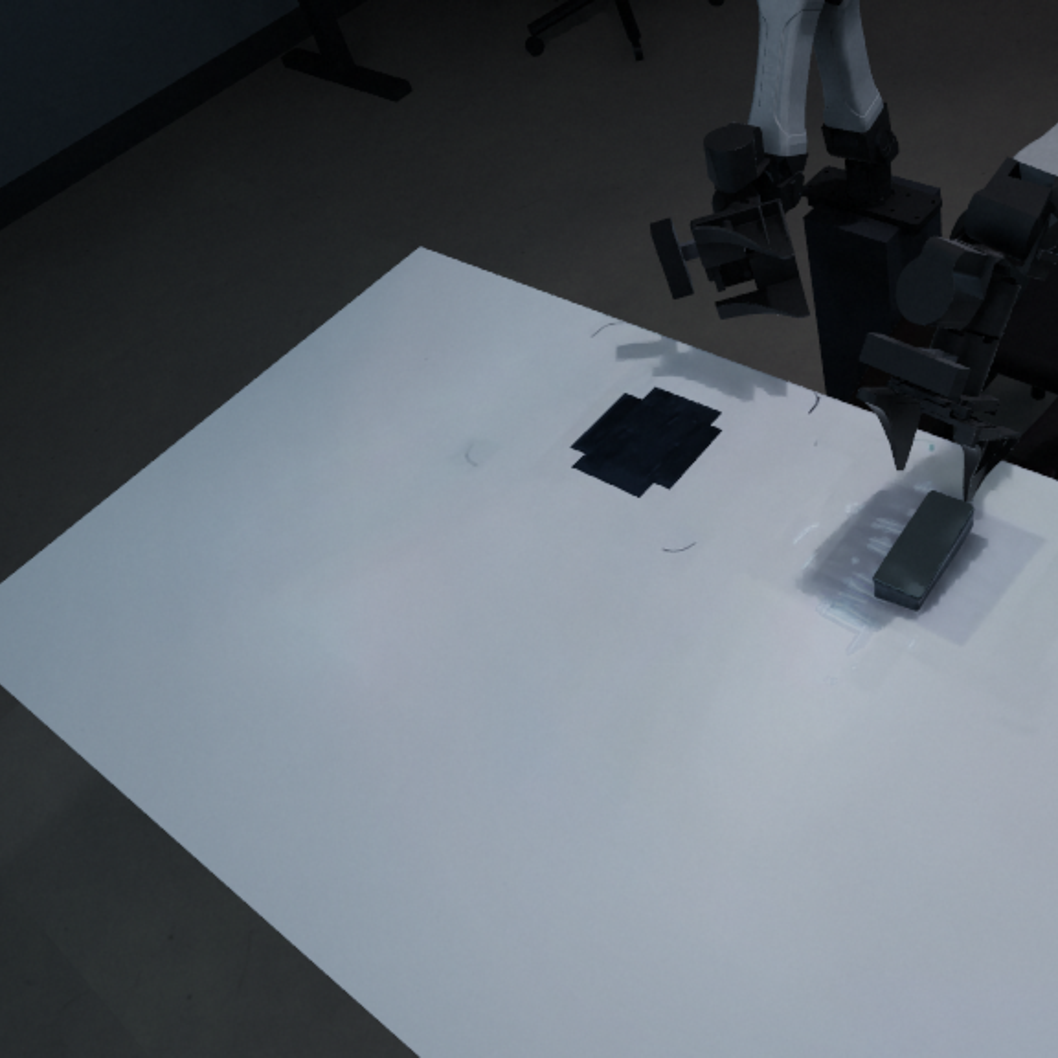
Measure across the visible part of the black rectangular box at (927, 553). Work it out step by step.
Physical size ≈ 5.5 cm
Opposite edges: (900, 535), (947, 566)
Size in pixels = √((947 − 900)² + (566 − 535)²) = 56 px
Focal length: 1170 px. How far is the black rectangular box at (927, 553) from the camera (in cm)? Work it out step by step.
Depth = focal length × physical size / size in pixels = 1170 × 5.5 / 56 = 114.9 cm
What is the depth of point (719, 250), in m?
1.289
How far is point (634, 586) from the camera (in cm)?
119.6
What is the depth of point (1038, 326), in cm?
179.5
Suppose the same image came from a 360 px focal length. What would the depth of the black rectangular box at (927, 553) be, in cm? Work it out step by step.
Depth = focal length × physical size / size in pixels = 360 × 5.5 / 56 = 35.4 cm
